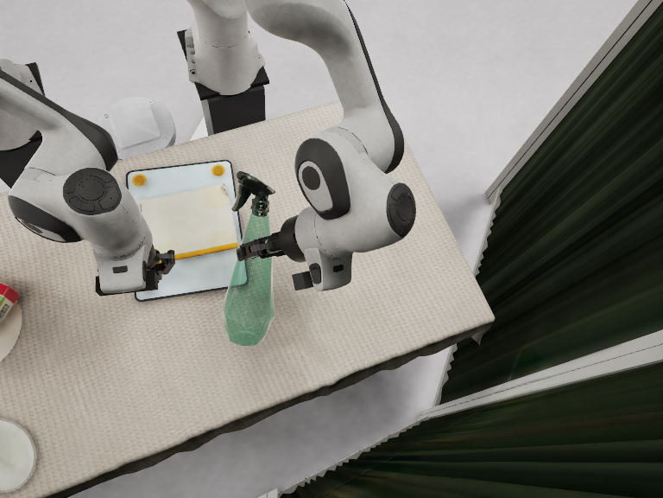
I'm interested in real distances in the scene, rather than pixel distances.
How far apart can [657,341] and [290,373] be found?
2.073 feet

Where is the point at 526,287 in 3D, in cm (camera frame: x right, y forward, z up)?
(46.9, 128.2, -9.3)

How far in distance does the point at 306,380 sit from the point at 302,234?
1.266 feet

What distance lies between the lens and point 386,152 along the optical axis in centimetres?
74.4

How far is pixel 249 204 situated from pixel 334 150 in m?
0.524

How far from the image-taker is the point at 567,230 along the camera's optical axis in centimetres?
116.0

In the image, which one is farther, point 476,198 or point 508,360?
point 476,198

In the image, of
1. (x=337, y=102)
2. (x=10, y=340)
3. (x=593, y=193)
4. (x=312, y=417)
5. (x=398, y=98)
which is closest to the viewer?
(x=10, y=340)

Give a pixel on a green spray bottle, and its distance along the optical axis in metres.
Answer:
[242,306], 0.929 metres

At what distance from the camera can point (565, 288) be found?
1.051 metres

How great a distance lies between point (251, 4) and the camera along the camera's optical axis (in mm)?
630

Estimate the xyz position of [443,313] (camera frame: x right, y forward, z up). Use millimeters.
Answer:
(236, 1122, -136)

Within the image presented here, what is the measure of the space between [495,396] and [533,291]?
0.257 m

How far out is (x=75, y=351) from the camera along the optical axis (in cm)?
102.2

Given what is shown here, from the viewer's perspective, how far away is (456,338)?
117.5 cm

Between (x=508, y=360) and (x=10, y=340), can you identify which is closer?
(x=10, y=340)

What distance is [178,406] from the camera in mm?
1004

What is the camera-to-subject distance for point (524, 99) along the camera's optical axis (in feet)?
7.408
